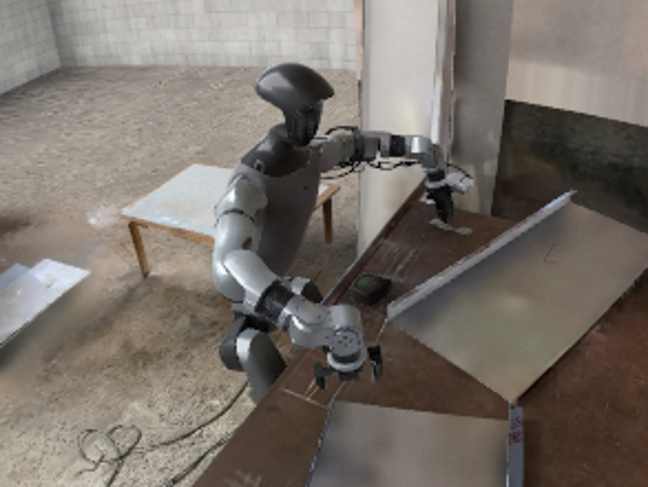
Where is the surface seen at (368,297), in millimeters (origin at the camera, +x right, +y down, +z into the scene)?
(96, 117, 1213)

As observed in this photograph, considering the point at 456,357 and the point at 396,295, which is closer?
the point at 456,357

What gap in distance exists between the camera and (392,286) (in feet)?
4.23

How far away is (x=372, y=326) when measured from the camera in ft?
3.86

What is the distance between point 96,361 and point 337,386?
1.57 metres

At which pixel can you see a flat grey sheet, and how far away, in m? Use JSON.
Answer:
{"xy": [472, 52], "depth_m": 2.005}

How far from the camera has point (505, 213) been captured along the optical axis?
230.6 centimetres

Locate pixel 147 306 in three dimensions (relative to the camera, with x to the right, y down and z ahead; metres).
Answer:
(-0.830, 0.290, 2.545)

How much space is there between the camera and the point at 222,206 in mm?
962

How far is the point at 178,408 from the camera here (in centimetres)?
197.4

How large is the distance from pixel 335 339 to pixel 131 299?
2.02 m

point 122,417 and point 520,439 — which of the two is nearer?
point 520,439

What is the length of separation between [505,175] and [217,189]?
54.49 inches

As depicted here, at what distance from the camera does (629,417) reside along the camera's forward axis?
0.91 m

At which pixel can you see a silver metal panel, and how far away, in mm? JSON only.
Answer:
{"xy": [469, 319], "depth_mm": 1173}

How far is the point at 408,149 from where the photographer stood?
133.8cm

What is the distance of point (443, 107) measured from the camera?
217.0 centimetres

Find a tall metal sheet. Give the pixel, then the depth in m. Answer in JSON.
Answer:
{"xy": [399, 80], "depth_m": 2.159}

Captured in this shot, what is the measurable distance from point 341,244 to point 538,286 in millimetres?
1659

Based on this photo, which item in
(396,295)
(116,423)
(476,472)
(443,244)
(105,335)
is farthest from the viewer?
(105,335)
